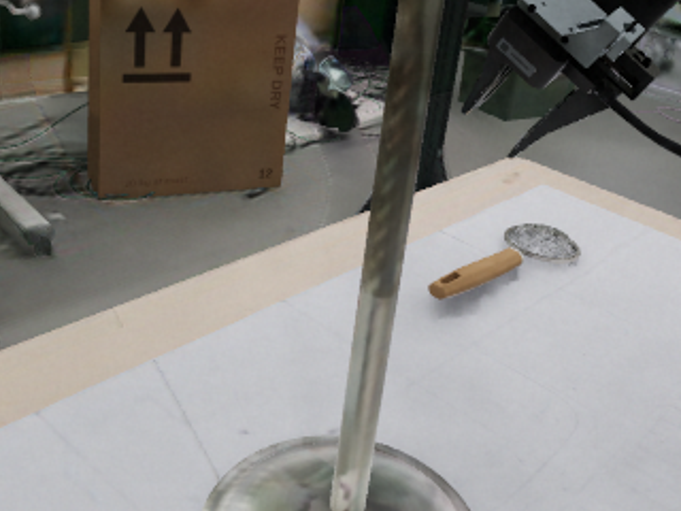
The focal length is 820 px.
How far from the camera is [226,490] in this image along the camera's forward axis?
0.462 metres

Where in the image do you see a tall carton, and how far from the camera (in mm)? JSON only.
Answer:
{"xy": [173, 18], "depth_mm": 1987}

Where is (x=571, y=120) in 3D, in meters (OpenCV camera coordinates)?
(0.141, -0.083, 0.495)

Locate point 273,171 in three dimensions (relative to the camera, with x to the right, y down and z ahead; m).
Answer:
(-0.188, -0.241, 2.321)

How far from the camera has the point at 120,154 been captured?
2.104 meters

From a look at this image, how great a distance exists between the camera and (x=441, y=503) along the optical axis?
1.507 feet

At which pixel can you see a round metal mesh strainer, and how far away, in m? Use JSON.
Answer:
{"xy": [441, 290], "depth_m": 0.639}

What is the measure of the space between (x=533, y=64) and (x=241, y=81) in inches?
70.66

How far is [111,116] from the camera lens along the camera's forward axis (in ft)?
6.709

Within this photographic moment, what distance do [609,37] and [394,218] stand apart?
0.510ft

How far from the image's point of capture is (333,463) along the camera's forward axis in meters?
0.467

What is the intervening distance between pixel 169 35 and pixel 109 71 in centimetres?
16.9

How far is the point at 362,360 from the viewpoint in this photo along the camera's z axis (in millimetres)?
385

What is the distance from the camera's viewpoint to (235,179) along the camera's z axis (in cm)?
228.2

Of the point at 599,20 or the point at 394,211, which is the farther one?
the point at 599,20

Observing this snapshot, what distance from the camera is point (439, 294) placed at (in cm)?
64.1

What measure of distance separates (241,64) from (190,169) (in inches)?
12.34
